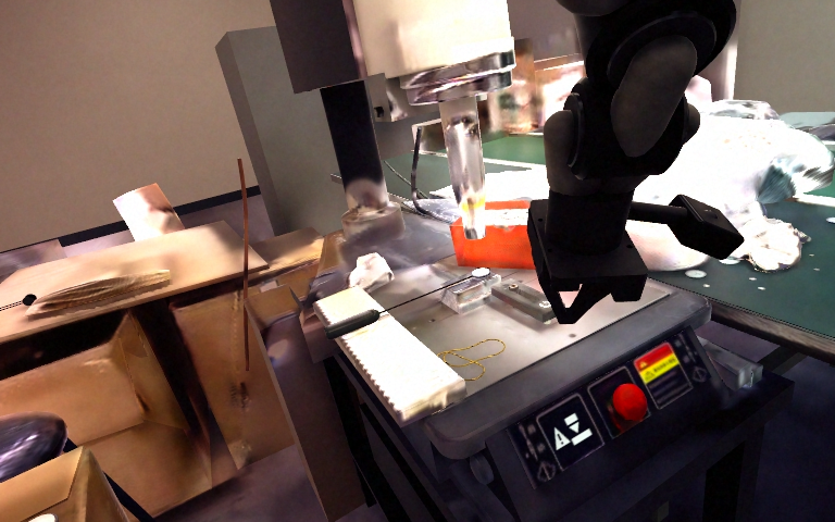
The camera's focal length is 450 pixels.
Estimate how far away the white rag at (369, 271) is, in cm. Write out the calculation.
Actual size ~ 7.2 cm
Endpoints: (345, 284), (386, 263)
Apparent size = sqrt((386 - 345)**2 + (284 - 263)**2) = 46 px
Distance from the camera = focal length * actual size / apparent size = 450 * 7.2 / 46 = 70.4 cm
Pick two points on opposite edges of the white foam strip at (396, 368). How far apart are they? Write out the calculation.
Actual size ~ 7.4 cm
Endpoints: (370, 388), (426, 347)
Apparent size = sqrt((426 - 370)**2 + (388 - 347)**2) = 69 px
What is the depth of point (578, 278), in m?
0.31
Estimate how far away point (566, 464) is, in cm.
41.2
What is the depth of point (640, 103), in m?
0.21
